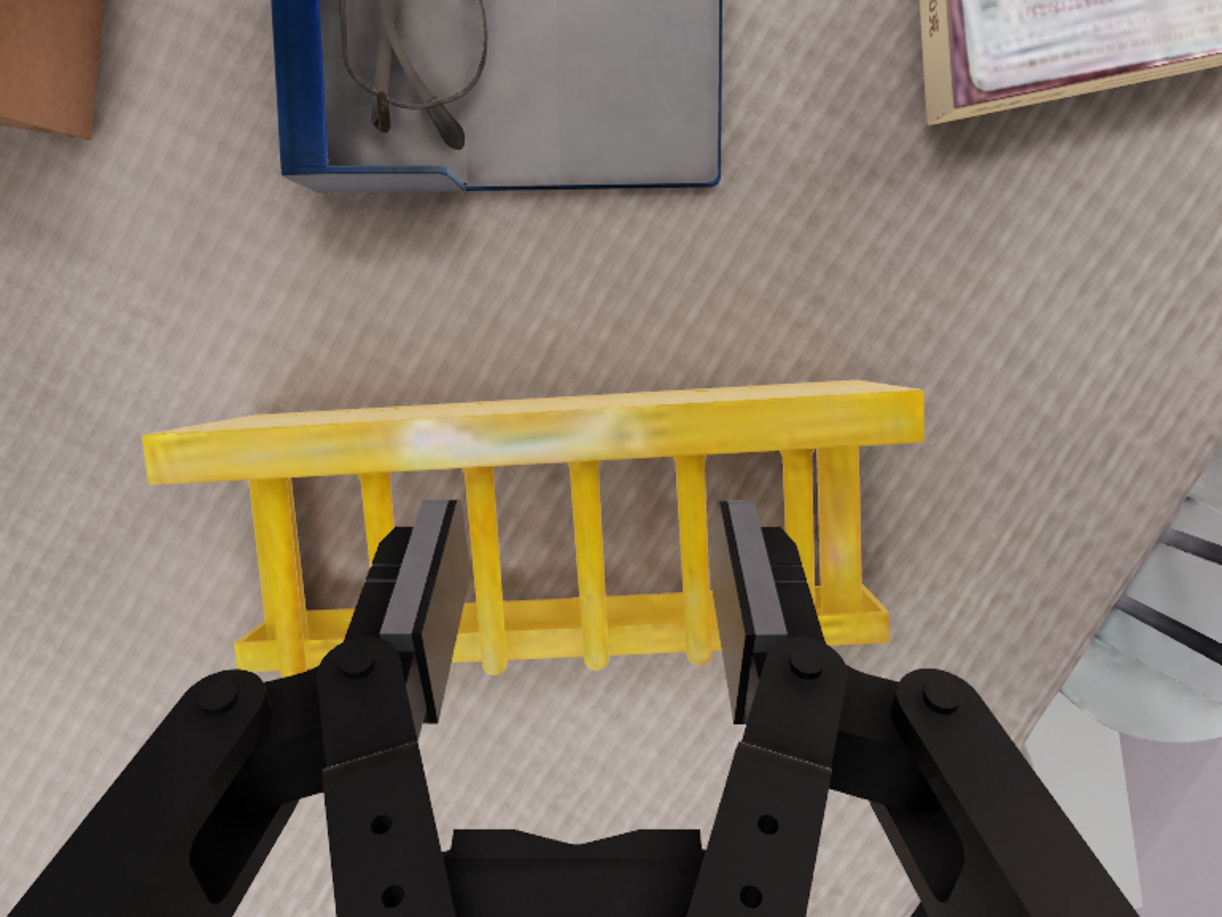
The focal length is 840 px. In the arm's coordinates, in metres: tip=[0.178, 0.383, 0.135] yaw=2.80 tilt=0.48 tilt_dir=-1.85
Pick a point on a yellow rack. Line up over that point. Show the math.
Yellow rack: at (433, 427)
Where the gripper would land: (611, 456)
Offset right in the image ≈ -0.047 m
Offset up in the image ≈ 0.017 m
Image right, in the arm's axes = (cos(yaw), sin(yaw)) = (cos(2.80), sin(2.80)) = (-0.942, 0.335)
Image up, in the arm's axes = (-sin(yaw), cos(yaw)) = (-0.335, -0.942)
Move = offset right × image right + offset up × image up = -0.047 × (-0.942, 0.335) + 0.017 × (-0.335, -0.942) = (0.039, -0.032) m
Goal = tip + move = (0.178, 0.383) + (0.039, -0.032) = (0.217, 0.351) m
Distance to move = √(0.039² + (-0.032)²) = 0.050 m
Lined up before the move (within 0.02 m)? 0.050 ≥ 0.02, so no
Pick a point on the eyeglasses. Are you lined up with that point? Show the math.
Eyeglasses: at (396, 59)
Where the gripper would land: (611, 456)
Offset right in the image ≈ -0.068 m
Offset up in the image ≈ 0.129 m
Image right, in the arm's axes = (cos(yaw), sin(yaw)) = (cos(2.80), sin(2.80)) = (-0.942, 0.335)
Image up, in the arm's axes = (-sin(yaw), cos(yaw)) = (-0.335, -0.942)
Move = offset right × image right + offset up × image up = -0.068 × (-0.942, 0.335) + 0.129 × (-0.335, -0.942) = (0.021, -0.144) m
Goal = tip + move = (0.178, 0.383) + (0.021, -0.144) = (0.199, 0.239) m
Distance to move = √(0.021² + (-0.144)²) = 0.146 m
Lined up (within 0.02 m)? 0.146 ≥ 0.02, so no
